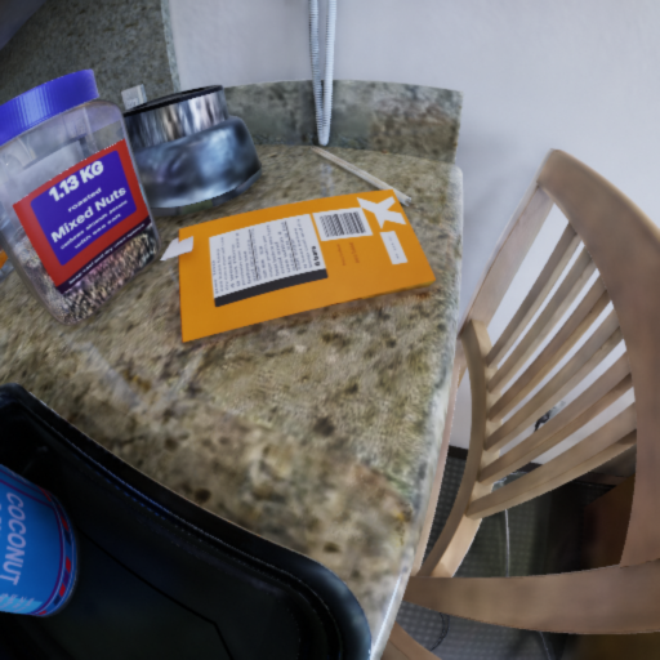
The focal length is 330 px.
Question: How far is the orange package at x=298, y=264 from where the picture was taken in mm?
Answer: ~195 mm

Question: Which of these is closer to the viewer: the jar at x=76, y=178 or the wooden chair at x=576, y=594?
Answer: the wooden chair

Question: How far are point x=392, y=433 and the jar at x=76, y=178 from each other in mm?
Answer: ~245 mm

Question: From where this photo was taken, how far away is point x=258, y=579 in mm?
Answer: ~100 mm

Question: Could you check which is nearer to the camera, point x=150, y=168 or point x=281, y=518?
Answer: point x=281, y=518

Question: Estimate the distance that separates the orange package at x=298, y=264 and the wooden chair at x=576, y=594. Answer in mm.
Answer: ~241 mm

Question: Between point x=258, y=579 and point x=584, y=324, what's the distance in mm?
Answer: ~315 mm

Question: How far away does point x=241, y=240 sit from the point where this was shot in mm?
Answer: ~193 mm

